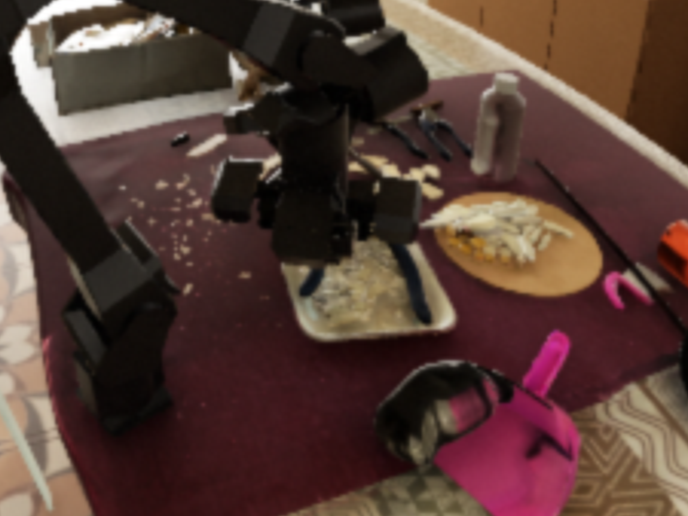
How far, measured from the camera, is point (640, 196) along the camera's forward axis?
94.5cm

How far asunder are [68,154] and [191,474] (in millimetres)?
602

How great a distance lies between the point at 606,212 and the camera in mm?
900

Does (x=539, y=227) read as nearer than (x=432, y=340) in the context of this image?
No

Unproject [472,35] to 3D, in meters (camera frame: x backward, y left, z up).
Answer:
(-1.472, -0.295, 0.486)

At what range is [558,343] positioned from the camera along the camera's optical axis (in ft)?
2.08

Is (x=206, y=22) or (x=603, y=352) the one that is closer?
(x=206, y=22)

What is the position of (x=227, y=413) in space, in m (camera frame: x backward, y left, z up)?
(-0.581, 0.098, -0.134)

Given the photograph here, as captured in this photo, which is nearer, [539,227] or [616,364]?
[616,364]

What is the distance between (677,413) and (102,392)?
0.53 meters

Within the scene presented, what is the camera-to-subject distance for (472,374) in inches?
21.80

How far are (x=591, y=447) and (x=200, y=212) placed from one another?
51.9 cm

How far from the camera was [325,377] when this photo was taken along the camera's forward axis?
0.62m

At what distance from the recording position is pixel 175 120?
1043 millimetres

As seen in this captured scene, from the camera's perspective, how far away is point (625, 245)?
839 mm

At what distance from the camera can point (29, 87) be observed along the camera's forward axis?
1174mm

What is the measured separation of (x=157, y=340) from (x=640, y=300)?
1.748 feet
